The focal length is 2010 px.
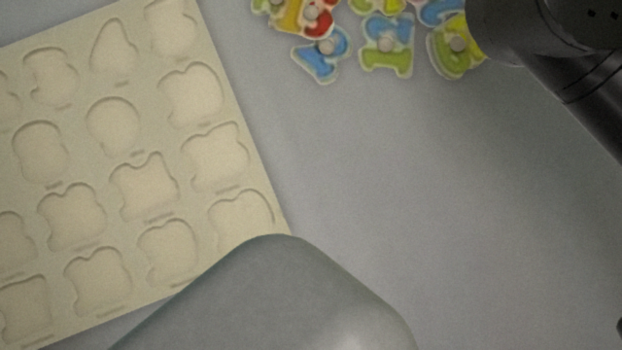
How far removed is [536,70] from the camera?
1219 millimetres

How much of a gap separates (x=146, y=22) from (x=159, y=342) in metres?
0.725

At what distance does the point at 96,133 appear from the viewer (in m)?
1.506

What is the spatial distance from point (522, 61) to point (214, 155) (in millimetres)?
349

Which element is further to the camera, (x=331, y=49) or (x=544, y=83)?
(x=331, y=49)

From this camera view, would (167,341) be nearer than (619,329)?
Yes

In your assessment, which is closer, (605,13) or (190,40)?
(605,13)

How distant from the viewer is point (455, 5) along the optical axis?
151.1 cm

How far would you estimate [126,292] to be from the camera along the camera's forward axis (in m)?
1.500

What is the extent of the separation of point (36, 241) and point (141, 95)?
134 millimetres

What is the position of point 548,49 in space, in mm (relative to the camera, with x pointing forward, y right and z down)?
(1186, 140, -74)

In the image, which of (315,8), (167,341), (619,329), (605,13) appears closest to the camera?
(167,341)

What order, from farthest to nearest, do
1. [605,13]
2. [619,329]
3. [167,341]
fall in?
[605,13] > [619,329] > [167,341]

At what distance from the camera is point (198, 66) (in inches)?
59.41

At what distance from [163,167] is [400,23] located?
0.682 feet

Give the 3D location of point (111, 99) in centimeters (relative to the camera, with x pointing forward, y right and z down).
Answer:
(150.8, -15.0, -5.6)

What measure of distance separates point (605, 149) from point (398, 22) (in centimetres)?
30.9

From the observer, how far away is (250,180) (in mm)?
1502

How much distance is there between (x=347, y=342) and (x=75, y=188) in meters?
0.747

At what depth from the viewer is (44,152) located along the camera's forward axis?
4.940 ft

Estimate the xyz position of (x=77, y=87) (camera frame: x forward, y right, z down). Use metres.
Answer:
(1.508, -0.175, -0.066)

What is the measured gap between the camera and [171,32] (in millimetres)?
1510

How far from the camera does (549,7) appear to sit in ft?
3.761
